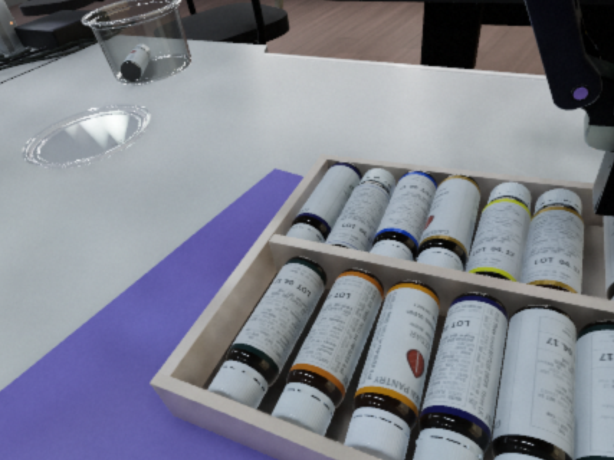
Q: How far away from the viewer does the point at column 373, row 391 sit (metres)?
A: around 0.149 m
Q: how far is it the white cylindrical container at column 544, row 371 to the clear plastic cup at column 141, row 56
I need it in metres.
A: around 0.514 m
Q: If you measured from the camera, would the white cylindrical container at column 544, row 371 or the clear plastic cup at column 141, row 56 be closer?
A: the white cylindrical container
